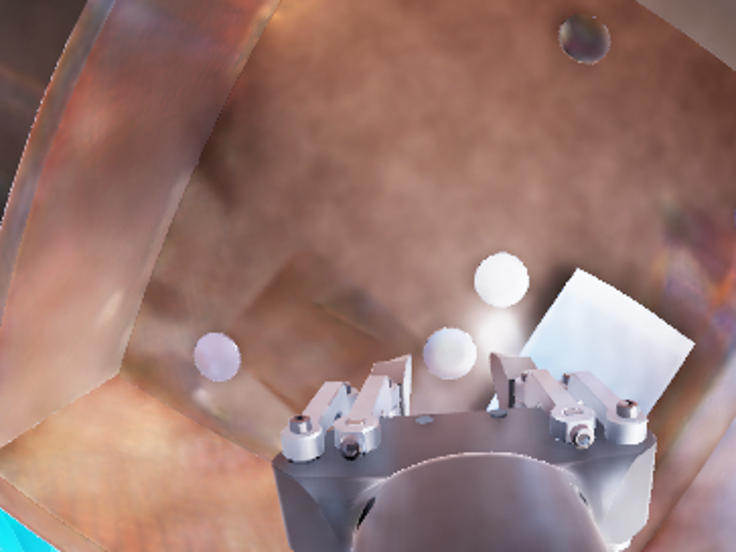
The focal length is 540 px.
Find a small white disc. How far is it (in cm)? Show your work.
Pixel: (443, 354)
Edges: (424, 353), (476, 353)
Size in pixels = 476 - 424 = 52 px
Real size ≈ 2.4 cm
Depth = focal length * real size / size in pixels = 540 * 2.4 / 52 = 24.9 cm
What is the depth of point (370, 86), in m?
0.226
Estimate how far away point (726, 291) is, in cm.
24.3
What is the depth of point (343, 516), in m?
0.105
